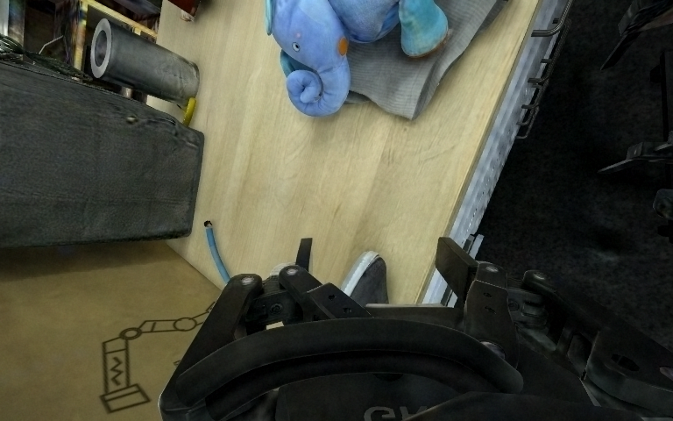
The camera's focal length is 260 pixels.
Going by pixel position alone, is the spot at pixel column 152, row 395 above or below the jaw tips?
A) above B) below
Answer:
B)
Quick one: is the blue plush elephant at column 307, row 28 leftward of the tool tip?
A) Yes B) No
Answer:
A)
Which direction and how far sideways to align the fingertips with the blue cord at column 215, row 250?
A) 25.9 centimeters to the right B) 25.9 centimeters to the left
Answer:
B)
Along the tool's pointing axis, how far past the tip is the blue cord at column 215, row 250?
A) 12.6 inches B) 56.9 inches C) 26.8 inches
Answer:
A)
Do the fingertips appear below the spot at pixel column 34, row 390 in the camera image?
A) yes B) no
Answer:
B)
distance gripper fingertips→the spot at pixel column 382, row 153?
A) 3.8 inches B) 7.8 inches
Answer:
B)
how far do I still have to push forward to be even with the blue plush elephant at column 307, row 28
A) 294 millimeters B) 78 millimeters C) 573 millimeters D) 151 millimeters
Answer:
D)
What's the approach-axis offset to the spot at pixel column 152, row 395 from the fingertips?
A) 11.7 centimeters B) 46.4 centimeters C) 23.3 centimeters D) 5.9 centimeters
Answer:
D)
